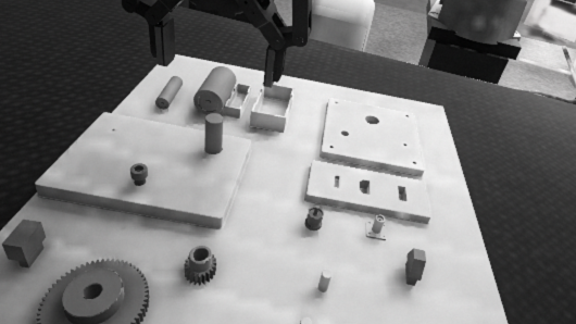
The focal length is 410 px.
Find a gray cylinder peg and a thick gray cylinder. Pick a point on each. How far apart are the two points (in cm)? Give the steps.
Gray cylinder peg: pixel (214, 137), depth: about 37.6 cm
Thick gray cylinder: pixel (210, 97), depth: about 44.4 cm
Gap across the image: about 4.6 cm
Depth gap = 44.4 - 37.6 = 6.8 cm
Distance = sqrt(gap across the image^2 + depth gap^2) = sqrt(4.6^2 + 6.8^2) = 8.2 cm
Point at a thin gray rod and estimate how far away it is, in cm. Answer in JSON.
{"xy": [160, 101], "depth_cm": 44.6}
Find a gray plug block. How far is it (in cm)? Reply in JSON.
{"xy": [15, 247], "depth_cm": 26.5}
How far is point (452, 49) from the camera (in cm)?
78.2
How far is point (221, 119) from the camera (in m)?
0.374
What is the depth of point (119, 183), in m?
0.338
